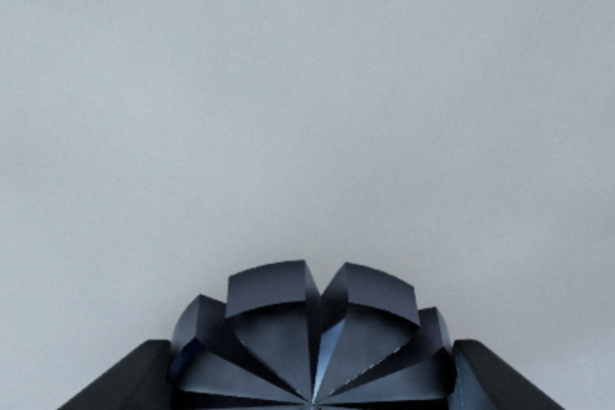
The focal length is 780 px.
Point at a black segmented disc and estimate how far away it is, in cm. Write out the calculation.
Pixel: (367, 389)
Edges: (169, 361), (457, 371)
Size in the image = √((457 − 169)² + (371 − 361)²) = 288 px
Real size ≈ 3.2 cm
Depth = focal length × real size / size in the image = 780 × 3.2 / 288 = 8.7 cm
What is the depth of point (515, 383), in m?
0.075
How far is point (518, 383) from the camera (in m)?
0.075
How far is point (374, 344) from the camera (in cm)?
8.3
